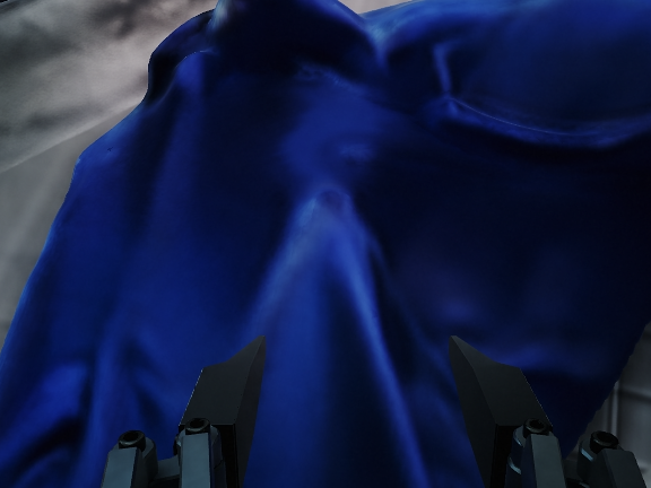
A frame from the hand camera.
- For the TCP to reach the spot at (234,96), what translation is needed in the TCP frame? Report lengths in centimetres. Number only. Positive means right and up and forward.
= [-6.6, 6.6, 17.6]
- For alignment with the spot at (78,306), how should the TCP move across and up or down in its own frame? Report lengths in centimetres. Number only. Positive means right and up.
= [-12.7, -2.4]
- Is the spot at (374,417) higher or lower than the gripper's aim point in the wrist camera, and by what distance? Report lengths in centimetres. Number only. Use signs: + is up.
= -4.1
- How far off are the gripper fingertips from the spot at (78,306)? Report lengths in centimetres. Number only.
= 15.3
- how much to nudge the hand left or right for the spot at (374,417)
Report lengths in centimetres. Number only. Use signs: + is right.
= 0.7
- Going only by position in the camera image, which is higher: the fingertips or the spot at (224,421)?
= the fingertips
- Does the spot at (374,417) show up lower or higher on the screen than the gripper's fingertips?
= lower
